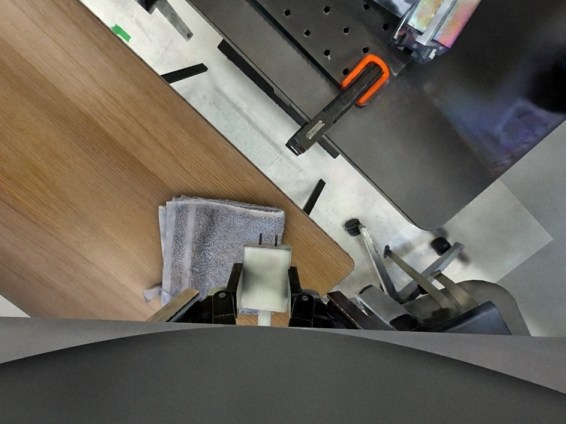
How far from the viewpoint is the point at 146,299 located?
1.156ft

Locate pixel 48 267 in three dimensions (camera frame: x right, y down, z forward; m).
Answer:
(-0.379, 0.088, 0.375)

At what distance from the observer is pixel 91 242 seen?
36.4 centimetres

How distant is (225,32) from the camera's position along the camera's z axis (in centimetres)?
22.8

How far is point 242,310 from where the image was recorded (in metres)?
0.369

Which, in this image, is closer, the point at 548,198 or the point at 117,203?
the point at 117,203

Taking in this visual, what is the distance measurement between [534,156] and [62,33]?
150.2 cm

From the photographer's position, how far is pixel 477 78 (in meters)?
0.242

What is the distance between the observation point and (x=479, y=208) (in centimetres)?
108.9

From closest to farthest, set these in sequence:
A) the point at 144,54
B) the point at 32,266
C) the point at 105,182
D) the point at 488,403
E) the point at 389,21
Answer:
1. the point at 488,403
2. the point at 389,21
3. the point at 105,182
4. the point at 32,266
5. the point at 144,54

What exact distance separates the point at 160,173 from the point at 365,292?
626mm

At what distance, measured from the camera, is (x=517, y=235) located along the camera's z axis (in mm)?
1122

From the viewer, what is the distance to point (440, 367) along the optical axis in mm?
17

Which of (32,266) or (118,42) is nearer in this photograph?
(118,42)

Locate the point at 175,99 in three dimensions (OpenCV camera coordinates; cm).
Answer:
(-14.6, -15.2, 31.0)

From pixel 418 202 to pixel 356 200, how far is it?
32.27 inches

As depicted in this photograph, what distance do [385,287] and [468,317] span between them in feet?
1.784
